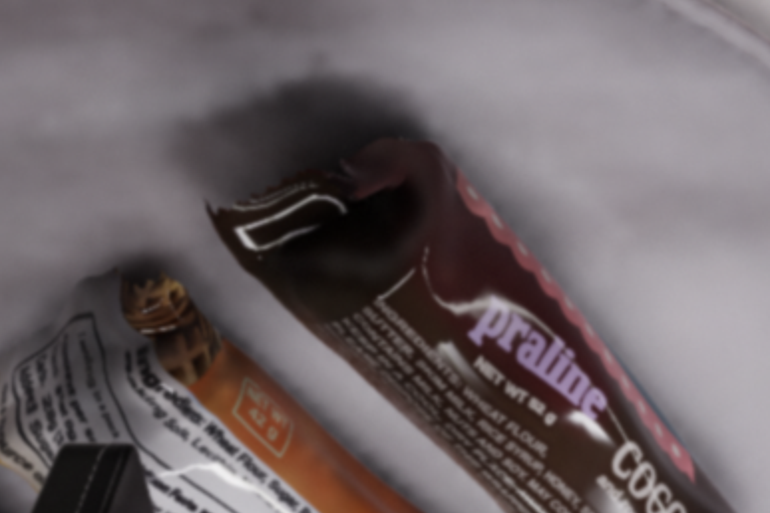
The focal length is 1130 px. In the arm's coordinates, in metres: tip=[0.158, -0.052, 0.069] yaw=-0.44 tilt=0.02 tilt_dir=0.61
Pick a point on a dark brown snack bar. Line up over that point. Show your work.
Dark brown snack bar: at (410, 329)
Going straight down, the gripper lands at: (523, 119)
Error right in the picture: about -0.016 m
Error up in the picture: about -0.018 m
Picture right, in the arm's axes = (cos(yaw), sin(yaw)) = (cos(-0.44), sin(-0.44)) = (0.905, -0.426)
Picture up, in the arm's axes = (-sin(yaw), cos(yaw)) = (0.426, 0.905)
Move = error right * picture right + error up * picture up = -0.016 * (0.905, -0.426) + (-0.018) * (0.426, 0.905) = (-0.022, -0.009) m
Goal = tip + move = (0.158, -0.052) + (-0.022, -0.009) = (0.136, -0.061) m
Distance to move = sqrt((-0.022)^2 + (-0.009)^2) = 0.024 m
Lined up already (within 0.02 m)? 0.024 >= 0.02, so no
